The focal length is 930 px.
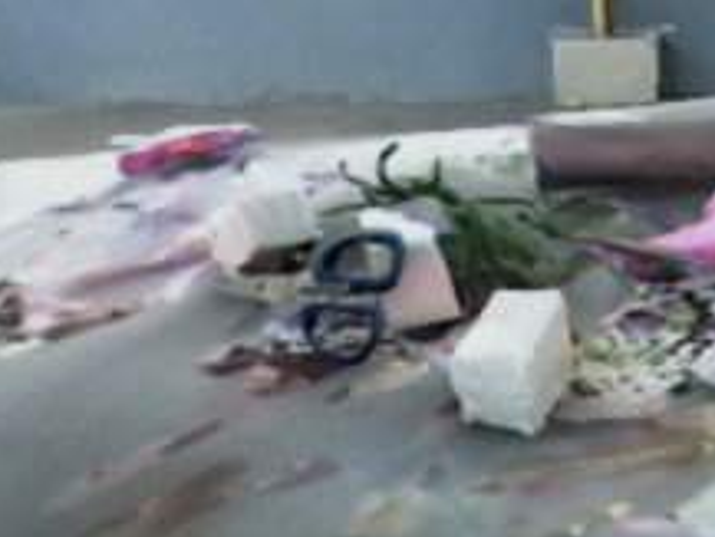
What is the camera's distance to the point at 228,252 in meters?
0.650

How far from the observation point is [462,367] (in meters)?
0.434

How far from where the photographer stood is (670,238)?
0.553 metres

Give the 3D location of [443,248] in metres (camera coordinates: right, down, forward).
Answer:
(0.052, -0.011, 0.534)

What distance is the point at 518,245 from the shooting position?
0.555 m

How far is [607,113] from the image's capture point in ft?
2.357

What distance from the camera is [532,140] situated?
71.6 cm

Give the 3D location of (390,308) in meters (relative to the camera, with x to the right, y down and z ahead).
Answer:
(0.022, 0.023, 0.541)

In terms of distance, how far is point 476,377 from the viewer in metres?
0.433

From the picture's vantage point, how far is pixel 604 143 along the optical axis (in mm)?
705
